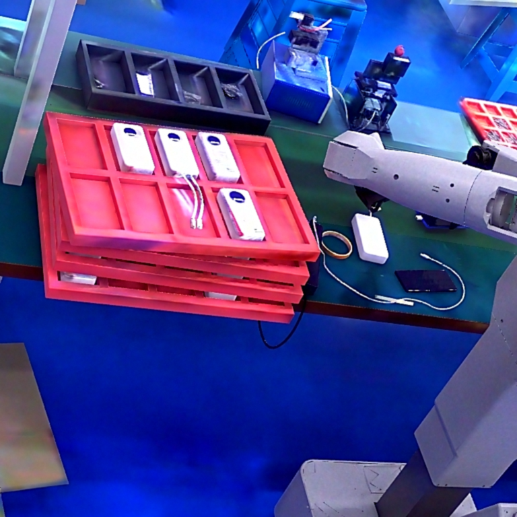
Question: Before I pick it up, is the white power bank near 236,212 wider than 10cm?
Answer: no

Question: Which is farther away in this picture, the black compartment tray near 124,85 or the red compartment tray near 476,116?
Answer: the red compartment tray

Question: how far is the red compartment tray near 476,116 from the white power bank near 236,212 in real life
Answer: 136cm

